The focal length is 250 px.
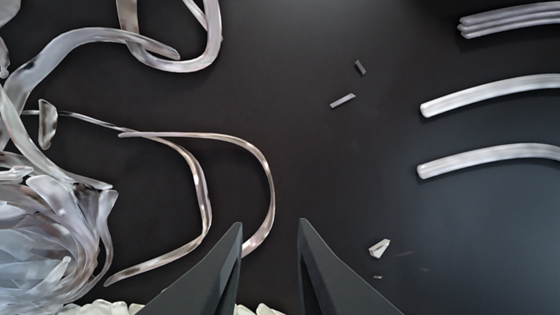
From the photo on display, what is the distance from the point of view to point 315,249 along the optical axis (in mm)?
82

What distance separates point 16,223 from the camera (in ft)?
0.417

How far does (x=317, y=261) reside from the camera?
0.074m

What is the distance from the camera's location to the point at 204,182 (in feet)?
0.544

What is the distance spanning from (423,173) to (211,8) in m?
0.168

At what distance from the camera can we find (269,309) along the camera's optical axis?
174 mm

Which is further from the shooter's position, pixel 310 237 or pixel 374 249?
pixel 374 249

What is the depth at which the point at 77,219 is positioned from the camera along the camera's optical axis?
139 millimetres

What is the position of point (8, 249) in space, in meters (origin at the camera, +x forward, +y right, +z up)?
(0.156, -0.173, -0.059)

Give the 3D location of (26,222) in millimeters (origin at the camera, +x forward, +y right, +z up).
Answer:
(131, -134, -35)

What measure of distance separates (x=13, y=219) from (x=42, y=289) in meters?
0.058

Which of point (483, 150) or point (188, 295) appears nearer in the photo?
point (188, 295)

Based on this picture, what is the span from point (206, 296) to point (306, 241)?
0.127 feet

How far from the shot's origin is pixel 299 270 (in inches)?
4.13

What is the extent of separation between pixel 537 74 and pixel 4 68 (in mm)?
326

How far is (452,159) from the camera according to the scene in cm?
16.5

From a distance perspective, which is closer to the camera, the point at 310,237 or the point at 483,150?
the point at 310,237

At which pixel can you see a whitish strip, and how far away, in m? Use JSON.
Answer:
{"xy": [252, 246], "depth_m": 0.166}
